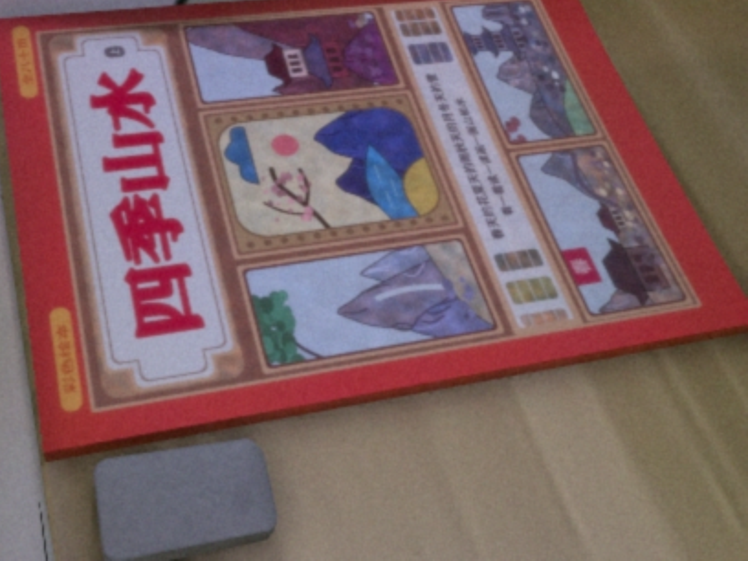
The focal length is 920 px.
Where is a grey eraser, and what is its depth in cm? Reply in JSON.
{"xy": [136, 523], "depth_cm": 21.5}
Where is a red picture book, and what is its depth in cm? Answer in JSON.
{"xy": [418, 131], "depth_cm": 29.4}
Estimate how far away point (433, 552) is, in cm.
22.8
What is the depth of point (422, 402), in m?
0.251
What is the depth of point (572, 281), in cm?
26.9
